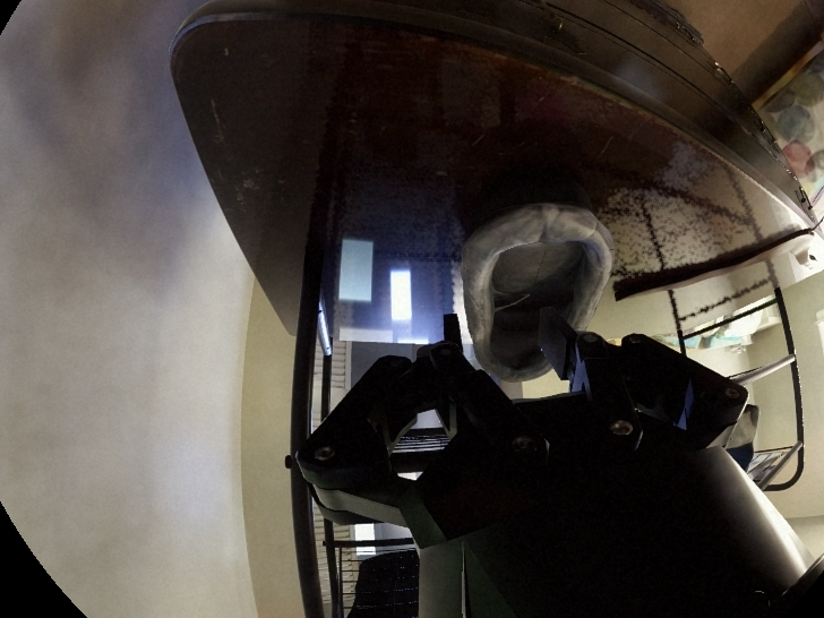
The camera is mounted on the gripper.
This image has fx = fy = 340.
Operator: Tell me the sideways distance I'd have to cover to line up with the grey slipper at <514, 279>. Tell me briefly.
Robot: Estimate: 0.021 m to the right.
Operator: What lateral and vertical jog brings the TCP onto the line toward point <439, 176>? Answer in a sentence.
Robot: The offset is 0.030 m to the left and 0.075 m up.
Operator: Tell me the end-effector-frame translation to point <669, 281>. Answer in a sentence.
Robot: In the end effector's own frame, reaching point <669, 281> takes a move of 0.230 m to the right, 0.022 m down and 0.140 m forward.
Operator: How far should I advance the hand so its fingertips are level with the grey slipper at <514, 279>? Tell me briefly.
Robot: Looks like 0.055 m.
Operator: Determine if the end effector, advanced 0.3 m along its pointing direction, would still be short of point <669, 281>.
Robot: no
